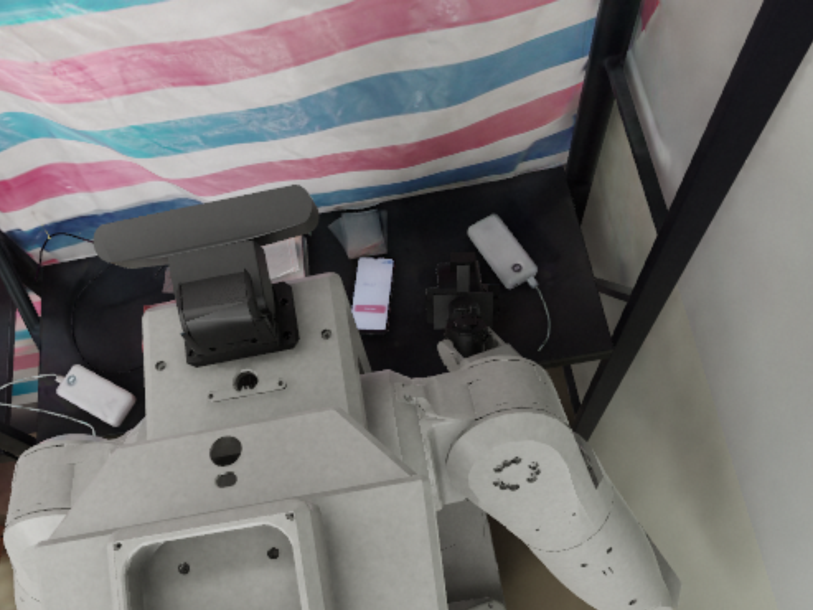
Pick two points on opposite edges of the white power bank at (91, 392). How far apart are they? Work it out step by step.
Real size: about 14.5 cm
Edges: (65, 377), (128, 413)
Size in pixels = sqrt((128 - 65)^2 + (413 - 377)^2) = 73 px
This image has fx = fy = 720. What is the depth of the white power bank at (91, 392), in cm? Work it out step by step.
Depth = focal length * real size / size in pixels = 720 * 14.5 / 73 = 143.0 cm
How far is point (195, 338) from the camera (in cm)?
56.8
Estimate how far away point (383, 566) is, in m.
0.463
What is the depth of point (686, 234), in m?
0.947
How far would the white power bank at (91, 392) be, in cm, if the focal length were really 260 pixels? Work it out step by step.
Depth = focal length * real size / size in pixels = 260 * 14.5 / 73 = 51.6 cm
